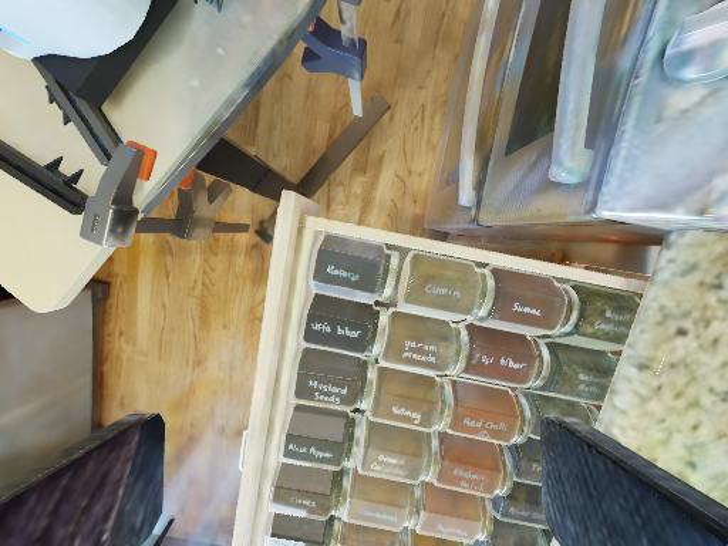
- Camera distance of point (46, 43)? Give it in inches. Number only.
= 8.7
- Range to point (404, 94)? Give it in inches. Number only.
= 40.6
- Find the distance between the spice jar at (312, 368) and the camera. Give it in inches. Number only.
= 12.7
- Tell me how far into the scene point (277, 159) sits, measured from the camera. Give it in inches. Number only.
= 42.5
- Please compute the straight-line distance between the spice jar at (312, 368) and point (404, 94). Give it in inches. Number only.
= 43.7
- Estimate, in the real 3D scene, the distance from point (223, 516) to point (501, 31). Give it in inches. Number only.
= 86.9
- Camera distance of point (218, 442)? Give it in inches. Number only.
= 51.0
